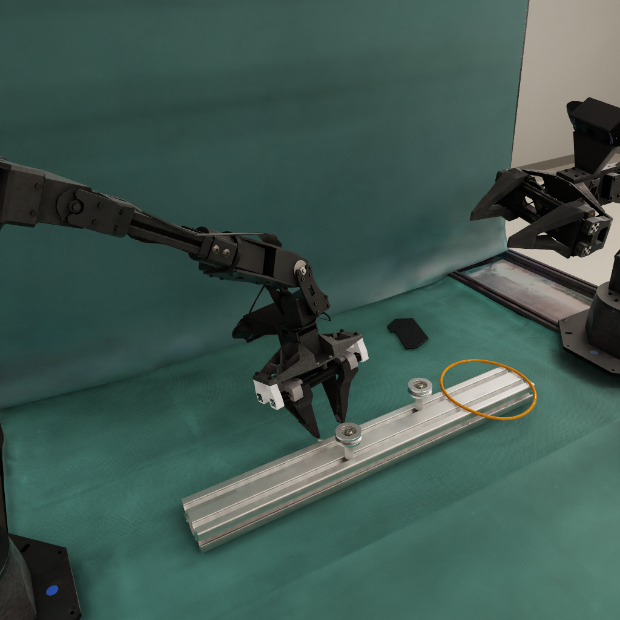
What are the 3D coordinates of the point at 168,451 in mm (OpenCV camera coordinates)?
(-190, 190, 787)

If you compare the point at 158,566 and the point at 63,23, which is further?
the point at 63,23

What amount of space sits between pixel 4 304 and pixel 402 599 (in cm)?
65.5

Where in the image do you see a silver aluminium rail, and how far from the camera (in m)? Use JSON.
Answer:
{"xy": [293, 485], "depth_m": 0.681}

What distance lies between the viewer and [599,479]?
705 mm

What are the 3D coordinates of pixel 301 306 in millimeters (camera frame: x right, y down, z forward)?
(-11, -5, 710)

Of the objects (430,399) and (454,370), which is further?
(454,370)

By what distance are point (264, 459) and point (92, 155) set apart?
0.478m

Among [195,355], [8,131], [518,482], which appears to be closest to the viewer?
[518,482]

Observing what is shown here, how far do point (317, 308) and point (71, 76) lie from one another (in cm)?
44.2

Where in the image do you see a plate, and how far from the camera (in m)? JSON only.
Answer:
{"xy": [402, 326], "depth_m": 1.041}

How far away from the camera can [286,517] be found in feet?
2.223

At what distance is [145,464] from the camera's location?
0.768 meters

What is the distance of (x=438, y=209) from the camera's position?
3.796 ft

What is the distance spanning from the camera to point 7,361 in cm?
86.4

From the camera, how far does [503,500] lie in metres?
0.684

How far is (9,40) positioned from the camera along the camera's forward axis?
28.25 inches

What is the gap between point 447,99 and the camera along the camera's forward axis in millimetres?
1065

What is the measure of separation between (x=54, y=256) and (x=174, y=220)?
18.1 centimetres
